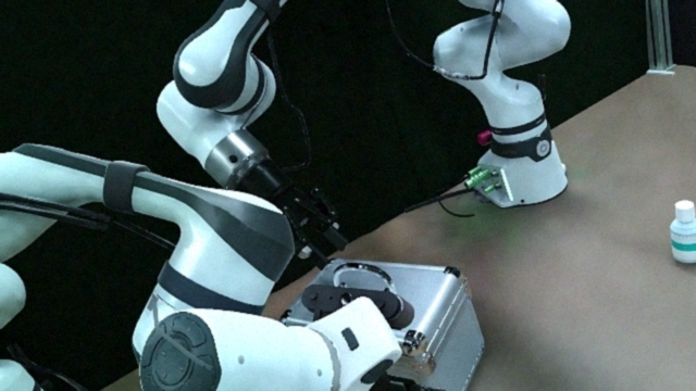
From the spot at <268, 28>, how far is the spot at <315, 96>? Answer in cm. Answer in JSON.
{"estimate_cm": 37.9}
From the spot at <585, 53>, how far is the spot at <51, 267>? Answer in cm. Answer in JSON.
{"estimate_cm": 132.5}
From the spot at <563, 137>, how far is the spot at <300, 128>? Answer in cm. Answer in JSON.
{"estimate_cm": 67.2}
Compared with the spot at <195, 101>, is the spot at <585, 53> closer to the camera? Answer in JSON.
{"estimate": false}
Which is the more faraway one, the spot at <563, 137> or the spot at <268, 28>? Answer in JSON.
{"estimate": "spot at <563, 137>"}
